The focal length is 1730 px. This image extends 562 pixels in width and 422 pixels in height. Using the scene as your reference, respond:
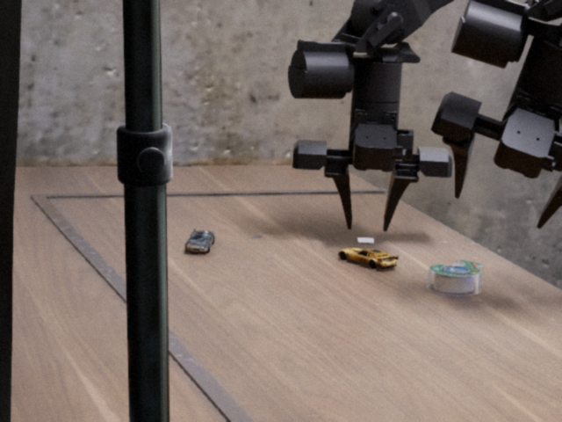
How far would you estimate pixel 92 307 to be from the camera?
170.9cm

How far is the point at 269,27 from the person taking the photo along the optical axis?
2.535 meters

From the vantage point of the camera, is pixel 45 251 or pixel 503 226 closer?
pixel 45 251

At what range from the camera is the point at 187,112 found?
2.524 metres

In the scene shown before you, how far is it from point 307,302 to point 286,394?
0.317 meters

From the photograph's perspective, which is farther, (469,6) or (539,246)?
(539,246)

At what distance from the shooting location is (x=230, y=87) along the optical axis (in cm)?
253.5

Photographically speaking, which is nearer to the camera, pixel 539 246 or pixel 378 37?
pixel 378 37

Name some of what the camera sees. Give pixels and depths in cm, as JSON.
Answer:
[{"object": "dark grey toy car", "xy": [197, 245], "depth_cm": 195.9}, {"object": "grey tape strip", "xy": [181, 355], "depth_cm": 154.5}, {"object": "green tape dispenser", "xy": [464, 274], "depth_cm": 181.7}, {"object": "yellow toy car", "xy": [385, 259], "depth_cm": 192.1}]

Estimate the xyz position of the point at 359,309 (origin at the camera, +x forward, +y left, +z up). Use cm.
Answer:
(174.8, -7.9, -9.9)

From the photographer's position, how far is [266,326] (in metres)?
1.665

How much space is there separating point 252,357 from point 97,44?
1010 mm

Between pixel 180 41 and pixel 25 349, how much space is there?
3.353 feet

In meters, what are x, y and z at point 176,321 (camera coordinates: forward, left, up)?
(1.670, 0.101, -0.106)

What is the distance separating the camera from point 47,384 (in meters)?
1.451

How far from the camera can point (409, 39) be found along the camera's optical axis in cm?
259.9

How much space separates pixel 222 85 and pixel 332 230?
0.481 meters

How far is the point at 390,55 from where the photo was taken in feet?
6.602
